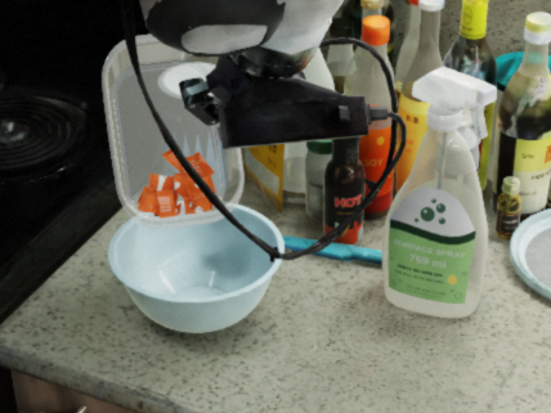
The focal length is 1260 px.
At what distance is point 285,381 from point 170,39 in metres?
0.415

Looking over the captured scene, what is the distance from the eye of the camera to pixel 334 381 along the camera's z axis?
1.268m

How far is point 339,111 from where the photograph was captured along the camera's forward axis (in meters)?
1.121

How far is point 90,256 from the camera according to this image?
4.759 feet

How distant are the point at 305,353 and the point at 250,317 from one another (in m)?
0.084

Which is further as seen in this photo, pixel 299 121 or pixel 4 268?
pixel 4 268

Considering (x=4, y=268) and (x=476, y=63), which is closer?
(x=4, y=268)

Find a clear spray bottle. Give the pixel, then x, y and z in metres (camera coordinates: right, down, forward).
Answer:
(440, 234), at (0.168, 0.029, 1.291)

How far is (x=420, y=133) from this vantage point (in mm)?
1465

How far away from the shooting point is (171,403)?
124.6 cm

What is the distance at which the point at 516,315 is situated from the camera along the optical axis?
135.4 cm

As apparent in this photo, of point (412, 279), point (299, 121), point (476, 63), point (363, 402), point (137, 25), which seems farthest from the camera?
point (137, 25)

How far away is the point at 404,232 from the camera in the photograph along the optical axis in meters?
1.306

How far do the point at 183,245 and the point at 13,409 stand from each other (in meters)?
0.270

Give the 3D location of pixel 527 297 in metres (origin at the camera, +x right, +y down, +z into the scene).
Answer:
(0.273, 0.099, 1.379)

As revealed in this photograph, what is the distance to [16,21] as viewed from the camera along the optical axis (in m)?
1.732

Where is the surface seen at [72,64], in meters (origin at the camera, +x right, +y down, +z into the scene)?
(-0.274, -0.191, 1.702)

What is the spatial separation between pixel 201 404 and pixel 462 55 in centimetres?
50.9
